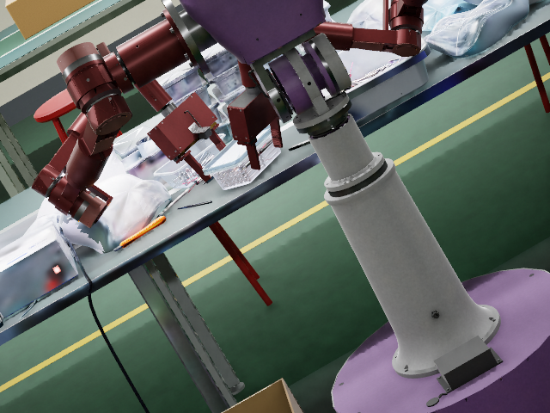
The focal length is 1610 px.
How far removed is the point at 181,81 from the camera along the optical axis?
3929 millimetres

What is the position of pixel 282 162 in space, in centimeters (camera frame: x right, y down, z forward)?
(1.6, -10.0, 361.6)

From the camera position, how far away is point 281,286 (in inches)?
202.75

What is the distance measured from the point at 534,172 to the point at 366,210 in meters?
1.774

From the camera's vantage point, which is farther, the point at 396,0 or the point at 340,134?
the point at 396,0

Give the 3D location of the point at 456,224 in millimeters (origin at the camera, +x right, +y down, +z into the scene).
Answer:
(549, 56, 4862)

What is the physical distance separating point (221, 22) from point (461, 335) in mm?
824

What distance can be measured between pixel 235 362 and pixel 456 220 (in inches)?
31.53

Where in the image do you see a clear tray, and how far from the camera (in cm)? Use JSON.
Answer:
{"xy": [243, 176], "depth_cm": 358.2}

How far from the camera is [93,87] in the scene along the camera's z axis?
123.56 inches

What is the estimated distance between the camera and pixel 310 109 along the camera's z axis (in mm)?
3291

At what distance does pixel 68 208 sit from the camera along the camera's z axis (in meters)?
3.459

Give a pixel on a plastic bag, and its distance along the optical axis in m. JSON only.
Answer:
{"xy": [463, 38], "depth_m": 3.615}

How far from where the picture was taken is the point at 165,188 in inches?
150.20

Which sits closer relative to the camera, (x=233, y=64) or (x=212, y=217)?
(x=212, y=217)

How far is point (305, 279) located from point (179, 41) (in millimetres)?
2046

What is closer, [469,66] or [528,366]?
[528,366]

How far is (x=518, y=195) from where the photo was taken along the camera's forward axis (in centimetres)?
482.1

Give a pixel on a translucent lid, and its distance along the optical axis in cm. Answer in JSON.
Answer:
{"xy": [237, 153], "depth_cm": 363.1}

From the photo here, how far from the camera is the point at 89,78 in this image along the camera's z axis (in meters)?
3.143
